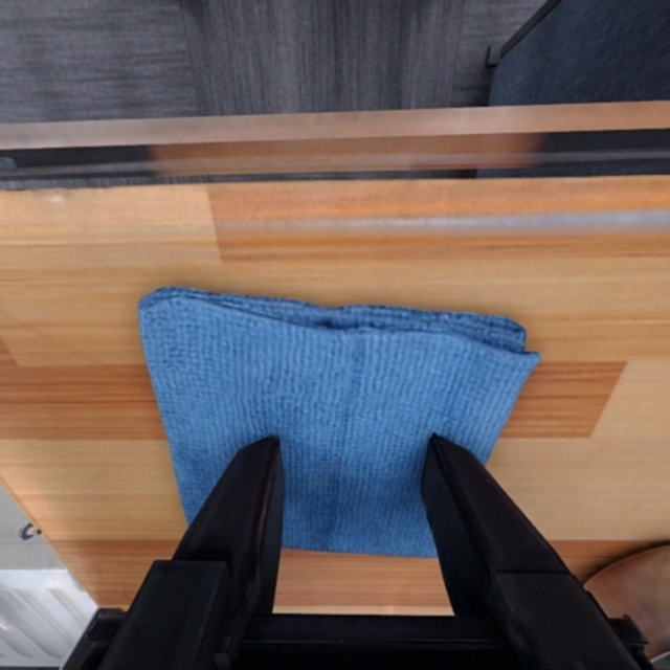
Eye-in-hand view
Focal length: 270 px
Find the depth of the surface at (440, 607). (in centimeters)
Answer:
14
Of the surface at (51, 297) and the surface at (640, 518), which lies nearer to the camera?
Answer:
surface at (51, 297)
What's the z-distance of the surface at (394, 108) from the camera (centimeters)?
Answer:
53
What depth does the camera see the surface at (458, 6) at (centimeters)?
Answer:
47
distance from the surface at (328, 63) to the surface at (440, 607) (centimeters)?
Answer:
75
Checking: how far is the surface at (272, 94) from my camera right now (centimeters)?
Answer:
52
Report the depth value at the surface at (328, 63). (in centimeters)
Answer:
50
